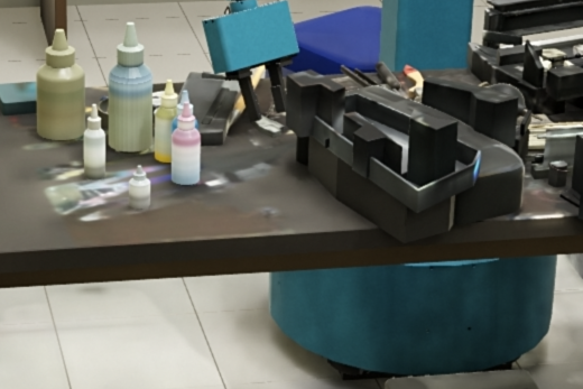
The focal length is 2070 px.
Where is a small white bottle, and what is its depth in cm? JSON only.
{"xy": [93, 160], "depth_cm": 296.8}
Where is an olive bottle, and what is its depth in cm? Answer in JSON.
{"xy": [67, 98], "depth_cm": 307.8}
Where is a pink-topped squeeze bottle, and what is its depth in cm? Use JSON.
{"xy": [184, 150], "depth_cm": 294.5}
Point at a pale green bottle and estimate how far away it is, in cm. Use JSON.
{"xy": [132, 74], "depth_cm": 302.4}
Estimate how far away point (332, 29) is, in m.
4.439
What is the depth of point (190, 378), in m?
3.916
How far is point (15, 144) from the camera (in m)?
3.098
